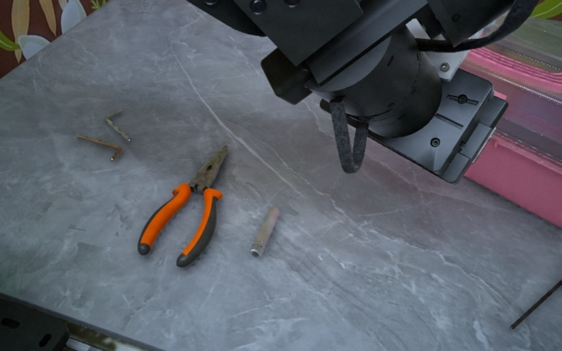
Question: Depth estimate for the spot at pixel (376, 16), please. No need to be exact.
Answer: It's about 21 cm away.

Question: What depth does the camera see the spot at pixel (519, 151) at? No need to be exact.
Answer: About 44 cm from the camera.

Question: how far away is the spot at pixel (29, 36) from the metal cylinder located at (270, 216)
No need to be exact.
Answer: About 57 cm.

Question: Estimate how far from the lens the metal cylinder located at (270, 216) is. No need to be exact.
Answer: 46 cm from the camera.

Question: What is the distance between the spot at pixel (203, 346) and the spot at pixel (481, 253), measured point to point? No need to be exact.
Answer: Roughly 27 cm in a straight line.

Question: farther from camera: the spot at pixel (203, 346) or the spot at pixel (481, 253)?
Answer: The spot at pixel (481, 253) is more distant.

